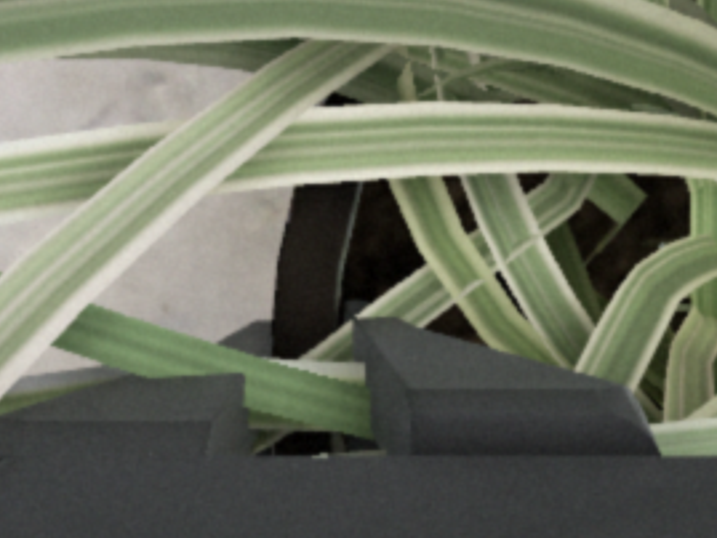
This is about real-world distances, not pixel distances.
- the spot at 179,177 to the spot at 326,6 dist: 2.2 centimeters
- depth to the spot at 363,350: 14.6 centimeters
- real distance the spot at 363,350 to the spot at 593,344: 2.9 centimeters
- 3D dist the spot at 51,54 to the spot at 153,99: 20.7 centimeters
- depth of the spot at 153,99: 32.4 centimeters
- nearest pick (the spot at 51,54, the spot at 209,222): the spot at 51,54
